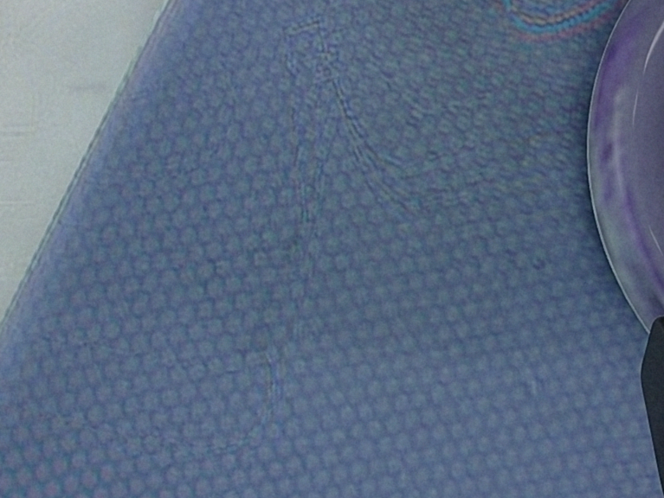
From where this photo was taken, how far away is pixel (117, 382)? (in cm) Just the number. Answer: 26
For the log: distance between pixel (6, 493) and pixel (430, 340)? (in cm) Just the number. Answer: 12
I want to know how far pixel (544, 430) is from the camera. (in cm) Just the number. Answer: 26
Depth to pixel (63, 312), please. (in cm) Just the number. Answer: 27
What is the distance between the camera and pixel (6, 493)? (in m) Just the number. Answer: 0.26
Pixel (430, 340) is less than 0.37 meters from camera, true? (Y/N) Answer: Y
